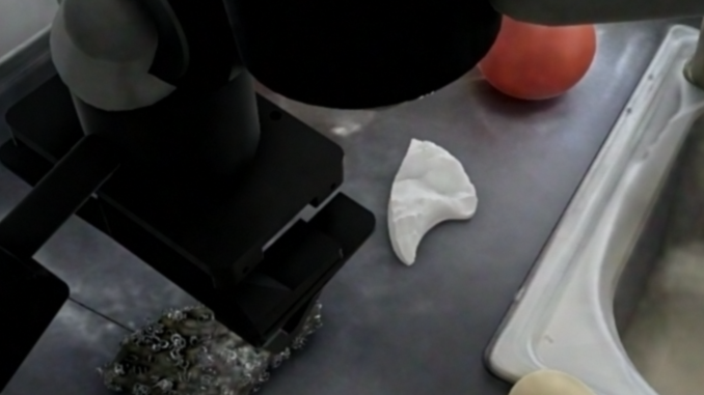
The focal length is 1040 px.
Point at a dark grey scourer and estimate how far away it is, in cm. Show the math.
Location: (171, 349)
Endpoints: (181, 308), (256, 390)
Size in pixels = √((256 − 181)² + (390 − 308)²) = 111 px
Real size ≈ 5.2 cm
Distance = focal length × real size ÷ size in pixels = 1040 × 5.2 ÷ 111 = 48.7 cm
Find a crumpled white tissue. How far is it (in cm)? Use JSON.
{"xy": [431, 196], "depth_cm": 58.0}
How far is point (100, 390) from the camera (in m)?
0.479
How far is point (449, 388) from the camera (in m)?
0.520
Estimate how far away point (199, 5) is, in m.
0.242
